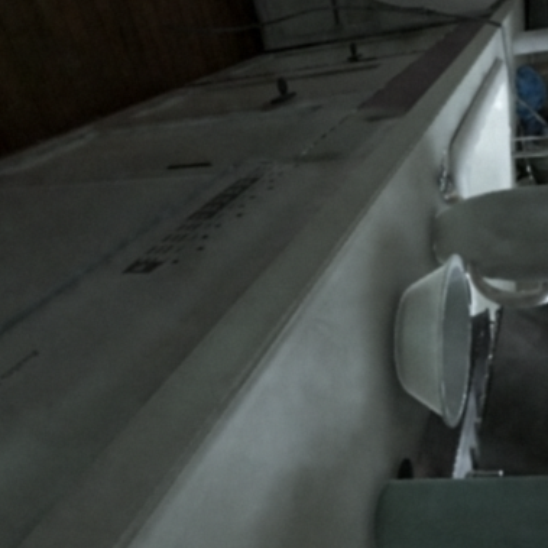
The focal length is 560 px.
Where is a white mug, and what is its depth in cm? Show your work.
Pixel: (483, 242)
Edge pixels: (512, 188), (520, 307)
Size in pixels = √((520 - 512)² + (307 - 188)²) = 119 px
Physical size ≈ 11.7 cm
Depth = focal length · physical size / size in pixels = 560 · 11.7 / 119 = 55.1 cm
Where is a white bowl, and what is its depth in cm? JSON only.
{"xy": [421, 330], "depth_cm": 40.8}
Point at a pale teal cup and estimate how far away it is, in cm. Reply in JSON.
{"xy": [466, 527], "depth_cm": 35.9}
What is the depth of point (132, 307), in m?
0.355
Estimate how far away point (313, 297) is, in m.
0.294
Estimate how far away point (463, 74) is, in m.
0.752
